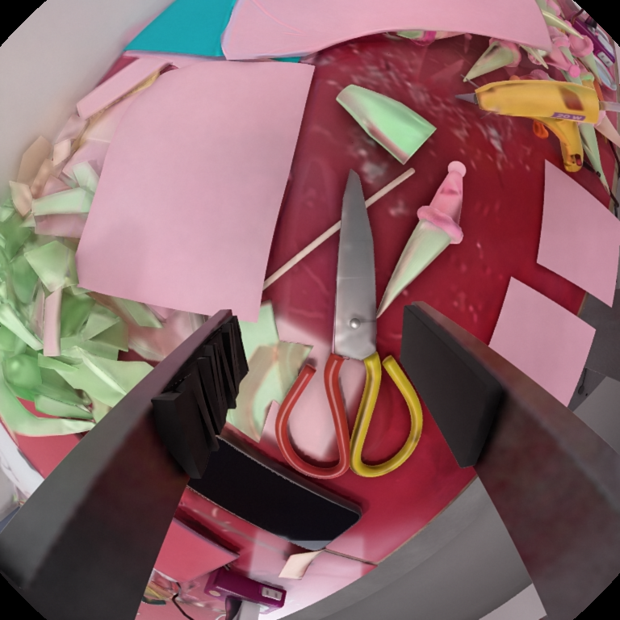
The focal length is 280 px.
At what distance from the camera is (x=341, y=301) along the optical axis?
18.5cm

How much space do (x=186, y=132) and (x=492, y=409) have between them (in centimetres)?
23.6

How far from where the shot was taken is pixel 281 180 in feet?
0.591

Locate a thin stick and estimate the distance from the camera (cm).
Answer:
[270, 278], 19.0 cm

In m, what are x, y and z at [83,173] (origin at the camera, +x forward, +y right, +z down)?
(0.164, -0.193, -0.116)

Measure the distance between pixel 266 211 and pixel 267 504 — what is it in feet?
0.797

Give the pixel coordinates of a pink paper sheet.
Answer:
(211, 124)

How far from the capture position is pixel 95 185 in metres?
0.166

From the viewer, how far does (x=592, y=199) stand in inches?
6.67

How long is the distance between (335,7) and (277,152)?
0.534ft

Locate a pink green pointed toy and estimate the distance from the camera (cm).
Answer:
(443, 211), 15.8 cm

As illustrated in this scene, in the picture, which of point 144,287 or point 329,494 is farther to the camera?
point 329,494

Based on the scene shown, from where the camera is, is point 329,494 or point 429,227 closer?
point 429,227

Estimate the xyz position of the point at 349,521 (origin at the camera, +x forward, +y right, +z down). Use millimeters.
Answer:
(209, 37, 198)

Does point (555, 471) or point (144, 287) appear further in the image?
point (144, 287)

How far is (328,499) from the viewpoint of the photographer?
0.207 metres

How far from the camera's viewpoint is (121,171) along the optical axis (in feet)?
0.531

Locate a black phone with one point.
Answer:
(297, 516)

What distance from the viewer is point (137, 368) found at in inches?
7.04

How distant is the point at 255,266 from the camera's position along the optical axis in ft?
0.583

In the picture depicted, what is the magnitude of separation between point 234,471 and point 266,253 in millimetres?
180
